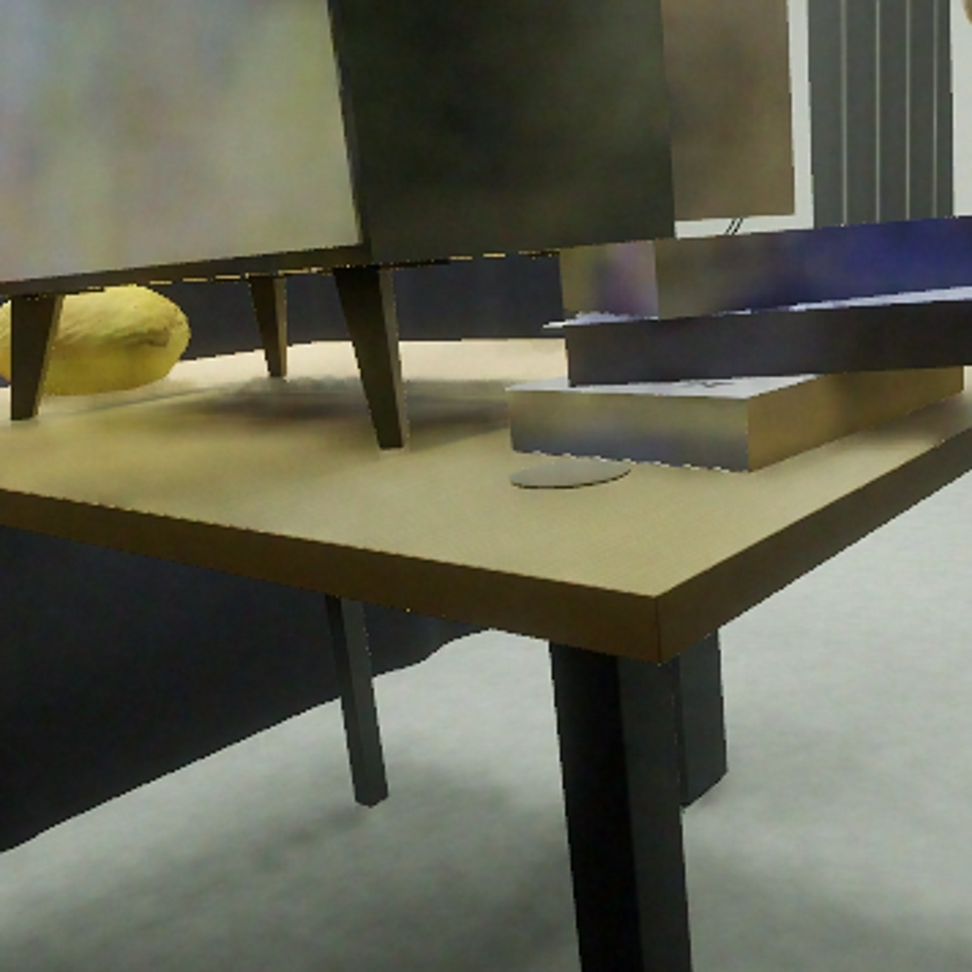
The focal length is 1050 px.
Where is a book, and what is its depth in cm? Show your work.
Pixel: (604, 342)
Edges: (795, 306), (799, 376)
Apparent size = √((799 - 795)² + (376 - 306)²) = 70 px
True size ≈ 3.7 cm
Depth = focal length · true size / apparent size = 1050 · 3.7 / 70 = 55.5 cm
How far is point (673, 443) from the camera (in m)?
0.533
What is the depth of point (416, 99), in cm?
61.5
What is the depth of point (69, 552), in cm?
168.9
